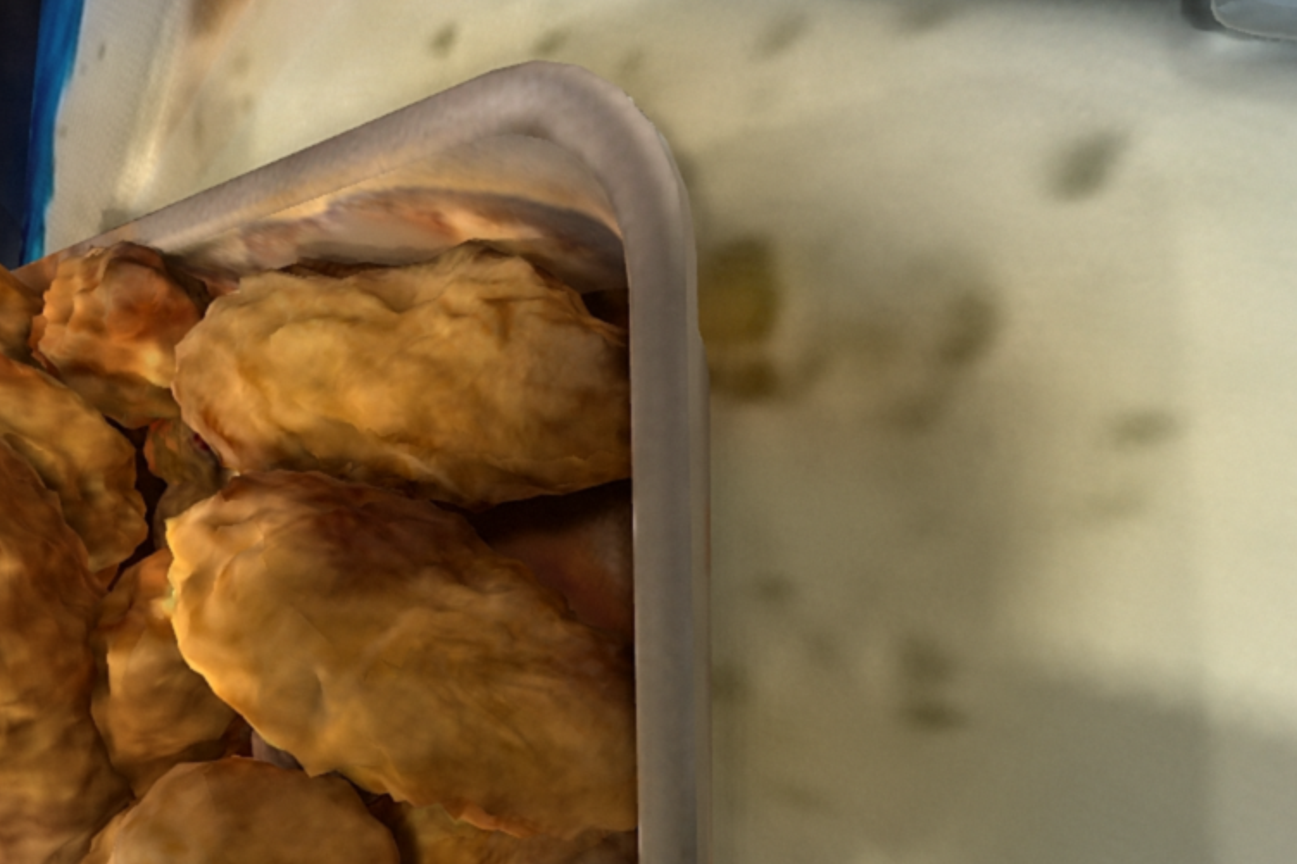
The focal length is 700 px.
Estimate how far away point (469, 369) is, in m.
0.126
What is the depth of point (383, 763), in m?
0.107
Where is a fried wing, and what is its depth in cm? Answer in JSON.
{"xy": [444, 699], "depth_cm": 10.7}
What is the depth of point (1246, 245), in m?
0.106
